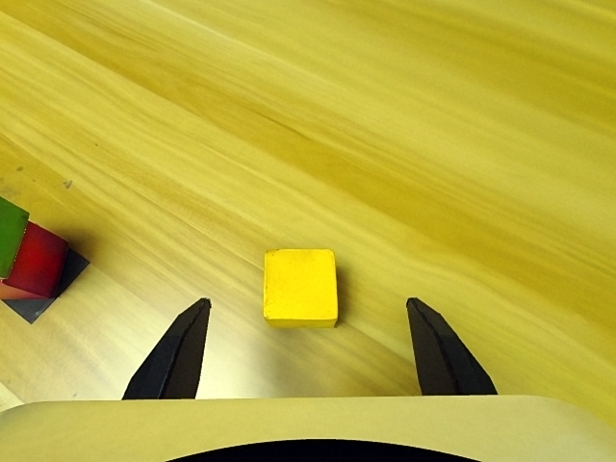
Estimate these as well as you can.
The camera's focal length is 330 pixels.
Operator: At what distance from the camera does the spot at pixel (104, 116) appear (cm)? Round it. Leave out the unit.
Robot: 27
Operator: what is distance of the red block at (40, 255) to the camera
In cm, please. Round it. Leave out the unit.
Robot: 20
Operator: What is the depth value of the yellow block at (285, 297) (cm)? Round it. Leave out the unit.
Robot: 17
